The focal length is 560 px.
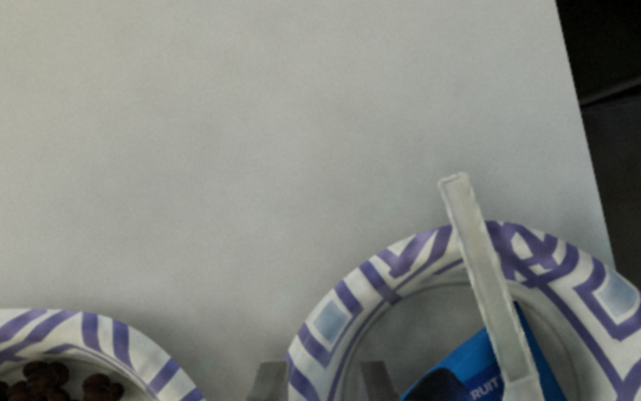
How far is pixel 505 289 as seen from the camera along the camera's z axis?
0.638 feet

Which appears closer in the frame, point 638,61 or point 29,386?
point 29,386

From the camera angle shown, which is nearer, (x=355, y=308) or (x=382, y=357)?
(x=355, y=308)

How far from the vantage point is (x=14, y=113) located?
0.227m

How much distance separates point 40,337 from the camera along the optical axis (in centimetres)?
19.3

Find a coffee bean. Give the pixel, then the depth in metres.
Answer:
(53, 375), 0.215 metres

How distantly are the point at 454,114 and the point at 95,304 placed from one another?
16.6cm

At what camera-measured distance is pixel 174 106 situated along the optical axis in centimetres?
22.8

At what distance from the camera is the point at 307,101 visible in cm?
22.9

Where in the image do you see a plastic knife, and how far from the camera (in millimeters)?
(505, 339), 199 millimeters

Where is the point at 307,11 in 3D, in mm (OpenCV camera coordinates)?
(-5, -78, 229)

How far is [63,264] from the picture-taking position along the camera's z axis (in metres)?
0.227

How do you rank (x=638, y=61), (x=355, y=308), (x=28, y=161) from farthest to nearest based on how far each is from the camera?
1. (x=638, y=61)
2. (x=28, y=161)
3. (x=355, y=308)

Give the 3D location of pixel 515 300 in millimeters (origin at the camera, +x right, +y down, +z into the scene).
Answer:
(79, 40, 229)

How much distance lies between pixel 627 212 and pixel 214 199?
96.0cm

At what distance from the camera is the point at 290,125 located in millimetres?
229

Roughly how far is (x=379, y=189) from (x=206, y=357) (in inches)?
3.86

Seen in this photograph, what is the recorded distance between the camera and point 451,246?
194 millimetres

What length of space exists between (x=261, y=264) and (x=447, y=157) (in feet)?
0.288
